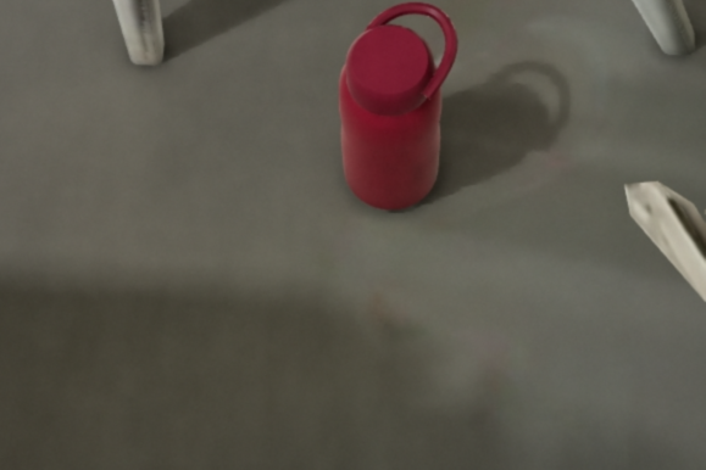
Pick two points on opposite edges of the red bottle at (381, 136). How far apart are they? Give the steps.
Real size ~ 6.6 cm
Edges: (341, 136), (439, 136)
Apparent size = 439 - 341 = 98 px
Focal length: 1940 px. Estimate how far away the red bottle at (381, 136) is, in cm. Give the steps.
Depth = focal length * real size / apparent size = 1940 * 6.6 / 98 = 130.7 cm
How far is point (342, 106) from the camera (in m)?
1.259
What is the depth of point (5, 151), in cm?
140.0
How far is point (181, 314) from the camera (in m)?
1.341
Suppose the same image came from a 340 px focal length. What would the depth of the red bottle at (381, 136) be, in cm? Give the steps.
Depth = focal length * real size / apparent size = 340 * 6.6 / 98 = 22.9 cm
